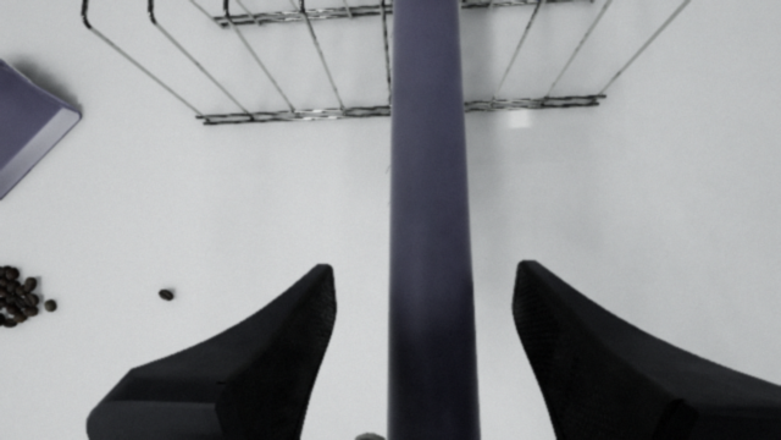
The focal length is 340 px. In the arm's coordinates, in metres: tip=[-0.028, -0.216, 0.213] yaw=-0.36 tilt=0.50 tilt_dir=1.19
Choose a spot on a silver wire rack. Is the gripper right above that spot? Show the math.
Silver wire rack: pixel (84, 3)
Where the gripper would land: (418, 264)
Error right in the image: about -0.168 m
Error up in the image: about 0.133 m
Image right, in the arm's axes = (cos(yaw), sin(yaw)) = (cos(-0.36), sin(-0.36)) = (0.936, -0.352)
Image up, in the arm's axes = (-sin(yaw), cos(yaw)) = (0.352, 0.936)
Move = error right * image right + error up * image up = -0.168 * (0.936, -0.352) + 0.133 * (0.352, 0.936) = (-0.110, 0.184) m
Target = tip + move = (-0.028, -0.216) + (-0.110, 0.184) = (-0.138, -0.032) m
Distance to move = sqrt((-0.110)^2 + 0.184^2) = 0.214 m
Lined up (within 0.02 m)? 0.214 >= 0.02, so no
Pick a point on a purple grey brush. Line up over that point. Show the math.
Purple grey brush: pixel (419, 146)
Where the gripper would land: (418, 264)
Error right in the image: about -0.001 m
Error up in the image: about 0.049 m
Image right, in the arm's axes = (cos(yaw), sin(yaw)) = (cos(-0.36), sin(-0.36)) = (0.936, -0.352)
Image up, in the arm's axes = (-sin(yaw), cos(yaw)) = (0.352, 0.936)
Move = error right * image right + error up * image up = -0.001 * (0.936, -0.352) + 0.049 * (0.352, 0.936) = (0.016, 0.046) m
Target = tip + move = (-0.028, -0.216) + (0.016, 0.046) = (-0.012, -0.170) m
Distance to move = sqrt(0.016^2 + 0.046^2) = 0.049 m
Lined up before moving (within 0.02 m)? 0.049 >= 0.02, so no
